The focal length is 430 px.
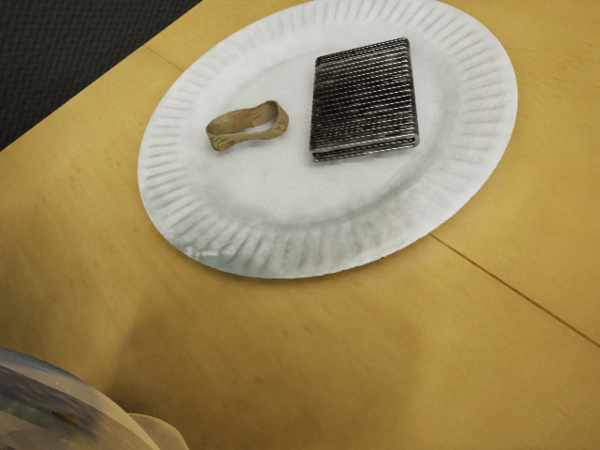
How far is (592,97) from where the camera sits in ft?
0.72

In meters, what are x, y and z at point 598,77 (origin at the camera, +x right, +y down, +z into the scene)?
(0.157, -0.078, 0.226)

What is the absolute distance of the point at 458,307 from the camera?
183 millimetres

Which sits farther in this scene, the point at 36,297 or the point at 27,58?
the point at 27,58

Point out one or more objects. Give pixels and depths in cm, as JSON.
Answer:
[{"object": "camouflage band", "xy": [216, 126], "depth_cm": 27.1}]

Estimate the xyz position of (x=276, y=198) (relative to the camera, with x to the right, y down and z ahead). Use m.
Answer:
(-0.014, -0.015, 0.244)

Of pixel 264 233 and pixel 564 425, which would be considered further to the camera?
pixel 264 233

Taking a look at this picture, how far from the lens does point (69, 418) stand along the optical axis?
41 millimetres

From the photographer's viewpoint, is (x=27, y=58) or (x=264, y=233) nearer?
(x=264, y=233)

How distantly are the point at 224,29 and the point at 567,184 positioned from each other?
28.6 centimetres

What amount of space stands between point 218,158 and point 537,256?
18.7cm

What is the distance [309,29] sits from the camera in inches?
12.15

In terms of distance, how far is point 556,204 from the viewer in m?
0.20

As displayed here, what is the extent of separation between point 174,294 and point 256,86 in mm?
159

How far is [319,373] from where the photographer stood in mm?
185

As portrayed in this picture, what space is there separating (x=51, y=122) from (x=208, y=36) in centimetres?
15.0

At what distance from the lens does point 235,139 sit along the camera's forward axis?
0.869 ft

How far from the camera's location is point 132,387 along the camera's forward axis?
0.21 meters
